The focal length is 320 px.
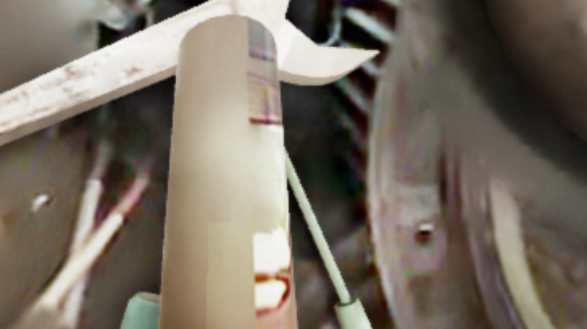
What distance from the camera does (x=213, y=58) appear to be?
0.284 ft

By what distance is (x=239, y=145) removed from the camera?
76mm

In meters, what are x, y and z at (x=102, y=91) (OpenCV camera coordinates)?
(-0.067, -0.026, 0.099)

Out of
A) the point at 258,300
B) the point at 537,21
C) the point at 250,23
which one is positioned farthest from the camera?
the point at 537,21

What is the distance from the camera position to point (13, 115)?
8.8 centimetres

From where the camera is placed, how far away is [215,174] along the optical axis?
72 millimetres

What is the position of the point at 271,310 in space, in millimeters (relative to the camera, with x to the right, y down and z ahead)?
(-6, 30, 65)

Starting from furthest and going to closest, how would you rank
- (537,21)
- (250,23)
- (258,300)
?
(537,21) → (250,23) → (258,300)

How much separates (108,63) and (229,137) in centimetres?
6.2

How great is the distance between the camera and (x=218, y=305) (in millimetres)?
61

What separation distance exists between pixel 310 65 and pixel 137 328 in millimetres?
106

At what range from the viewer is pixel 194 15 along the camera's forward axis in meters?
0.114

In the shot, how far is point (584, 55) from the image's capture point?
0.123 m

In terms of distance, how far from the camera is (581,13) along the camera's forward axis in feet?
0.378

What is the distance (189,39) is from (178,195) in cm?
5.0

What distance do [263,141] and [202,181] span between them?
0.019 meters

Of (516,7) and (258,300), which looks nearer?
(258,300)

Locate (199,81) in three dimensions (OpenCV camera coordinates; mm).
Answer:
(-27, -23, 85)

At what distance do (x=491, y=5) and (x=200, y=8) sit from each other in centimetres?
11.9

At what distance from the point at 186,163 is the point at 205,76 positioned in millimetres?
25

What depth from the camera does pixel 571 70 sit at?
132 mm

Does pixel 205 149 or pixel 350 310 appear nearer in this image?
pixel 205 149

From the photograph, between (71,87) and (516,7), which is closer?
(71,87)
